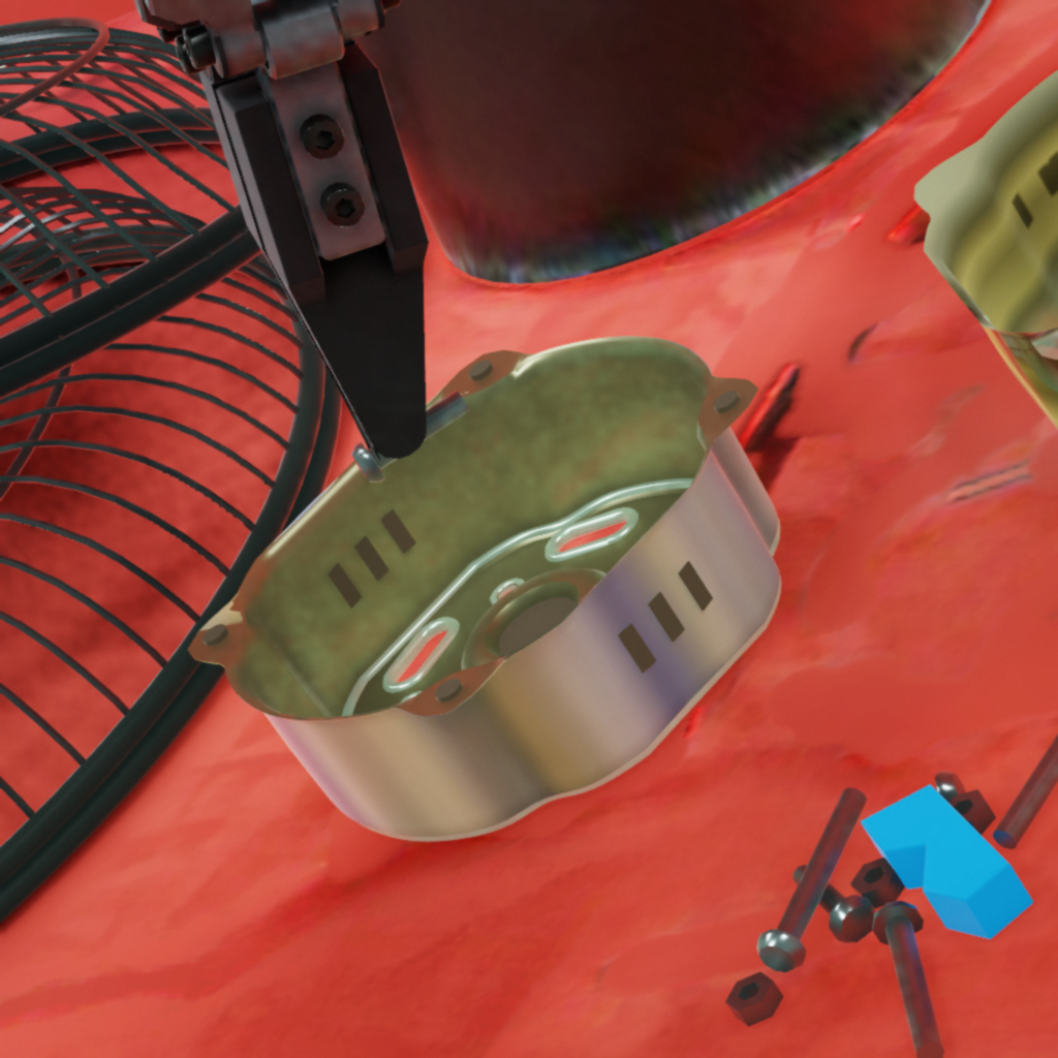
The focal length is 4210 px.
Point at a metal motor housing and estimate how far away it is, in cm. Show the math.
Position in the image: (587, 430)
Opposite edges: (318, 784), (740, 378)
Size in the image = √((740 − 318)² + (784 − 378)²) = 586 px
True size ≈ 8.3 cm
Distance from the camera = focal length × true size ÷ size in the image = 4210 × 8.3 ÷ 586 = 59.6 cm
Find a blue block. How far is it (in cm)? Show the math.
Position in the image: (972, 878)
Opposite edges: (921, 887), (977, 831)
Size in the image = √((977 − 921)² + (887 − 831)²) = 79 px
True size ≈ 1.0 cm
Distance from the camera = focal length × true size ÷ size in the image = 4210 × 1.0 ÷ 79 = 53.3 cm
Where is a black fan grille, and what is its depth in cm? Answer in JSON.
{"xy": [44, 345], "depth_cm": 68.0}
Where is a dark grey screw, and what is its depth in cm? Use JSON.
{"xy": [1022, 810], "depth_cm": 52.4}
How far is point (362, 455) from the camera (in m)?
0.592
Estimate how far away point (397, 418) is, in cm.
58.9
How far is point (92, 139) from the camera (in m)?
0.872
